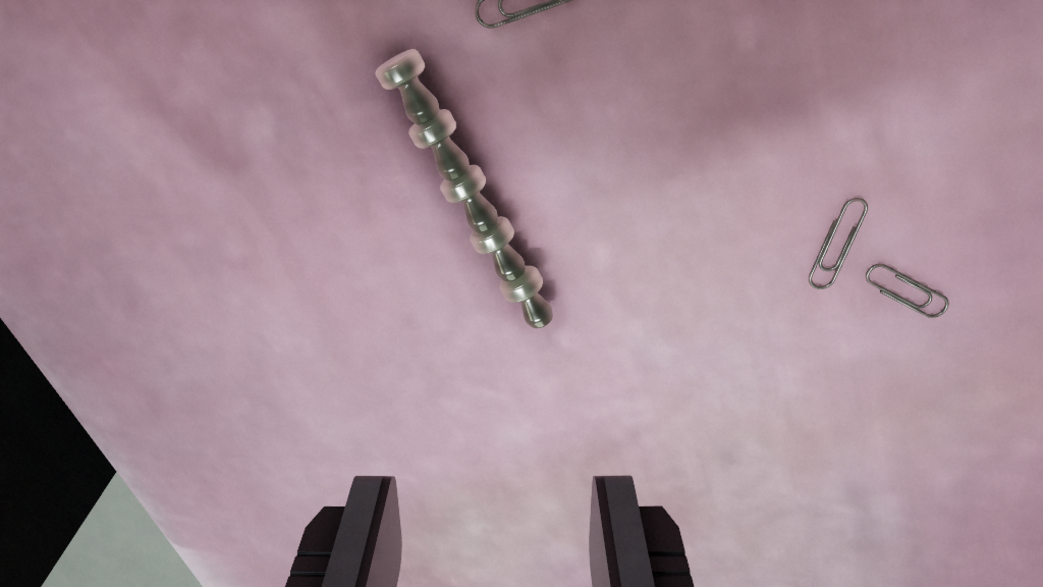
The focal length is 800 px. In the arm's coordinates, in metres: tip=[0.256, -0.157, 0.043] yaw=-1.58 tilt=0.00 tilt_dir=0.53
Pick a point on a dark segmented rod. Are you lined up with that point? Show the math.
Dark segmented rod: pixel (463, 179)
Spot straight below the gripper: (504, 282)
Offset right in the image ≈ -0.009 m
Offset up in the image ≈ 0.035 m
Image right, in the arm's axes = (cos(yaw), sin(yaw)) = (cos(-1.58), sin(-1.58)) = (-0.009, -1.000)
Image up, in the arm's axes = (-sin(yaw), cos(yaw)) = (1.000, -0.009)
Move = offset right × image right + offset up × image up = -0.009 × (-0.009, -1.000) + 0.035 × (1.000, -0.009) = (0.035, 0.009) m
Target = tip + move = (0.256, -0.157) + (0.035, 0.009) = (0.291, -0.148) m
Distance to move = √(0.035² + 0.009²) = 0.036 m
Lined up (within 0.02 m)? 0.036 ≥ 0.02, so no
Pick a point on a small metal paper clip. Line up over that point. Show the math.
Small metal paper clip: pixel (829, 238)
Spot straight below the gripper: (504, 282)
Offset right in the image ≈ 0.089 m
Offset up in the image ≈ 0.014 m
Image right, in the arm's axes = (cos(yaw), sin(yaw)) = (cos(-1.58), sin(-1.58)) = (-0.009, -1.000)
Image up, in the arm's axes = (-sin(yaw), cos(yaw)) = (1.000, -0.009)
Move = offset right × image right + offset up × image up = 0.089 × (-0.009, -1.000) + 0.014 × (1.000, -0.009) = (0.013, -0.089) m
Target = tip + move = (0.256, -0.157) + (0.013, -0.089) = (0.269, -0.246) m
Distance to move = √(0.013² + (-0.089)²) = 0.090 m
Lined up already (within 0.02 m)? 0.090 ≥ 0.02, so no
